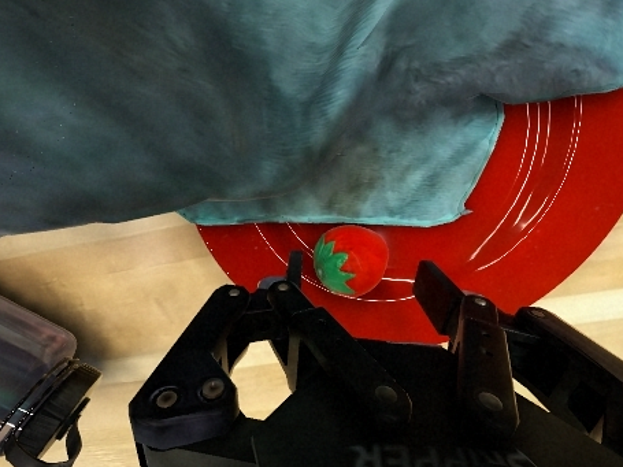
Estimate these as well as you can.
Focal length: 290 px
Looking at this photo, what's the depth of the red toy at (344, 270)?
16.1 centimeters
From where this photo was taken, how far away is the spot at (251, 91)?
12.4 centimeters
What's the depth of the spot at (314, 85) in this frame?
13.6 centimeters
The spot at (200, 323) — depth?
8.8 centimeters
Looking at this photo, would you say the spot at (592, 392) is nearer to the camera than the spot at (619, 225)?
yes
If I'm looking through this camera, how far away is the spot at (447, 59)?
14.6 centimeters
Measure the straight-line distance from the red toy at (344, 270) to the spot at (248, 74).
10.5 centimeters
